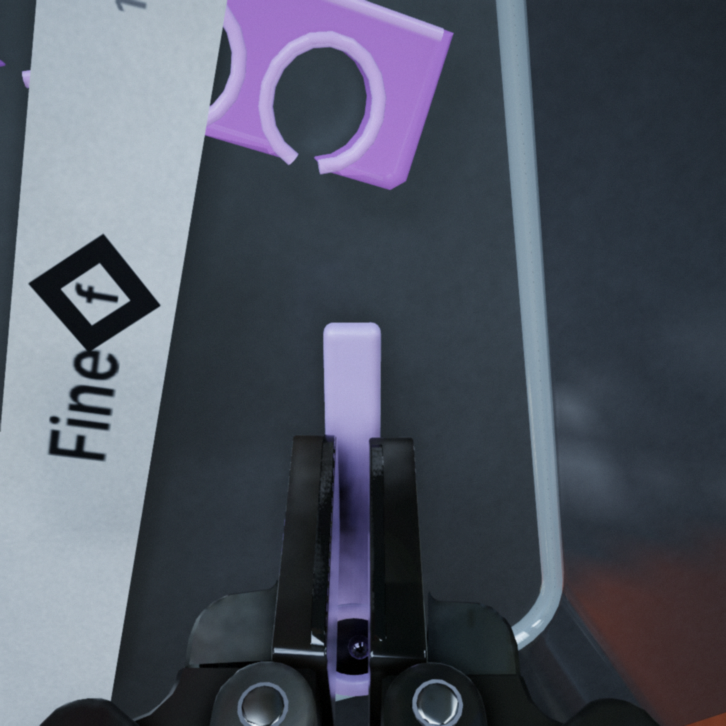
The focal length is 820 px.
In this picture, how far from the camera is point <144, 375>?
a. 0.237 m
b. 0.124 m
b
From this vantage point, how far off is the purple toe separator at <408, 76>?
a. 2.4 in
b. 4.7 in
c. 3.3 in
b
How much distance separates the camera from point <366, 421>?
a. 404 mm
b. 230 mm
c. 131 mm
c
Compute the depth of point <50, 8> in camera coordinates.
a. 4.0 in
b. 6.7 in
a
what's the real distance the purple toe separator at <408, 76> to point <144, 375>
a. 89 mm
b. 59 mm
b
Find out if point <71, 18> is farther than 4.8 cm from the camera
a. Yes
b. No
a
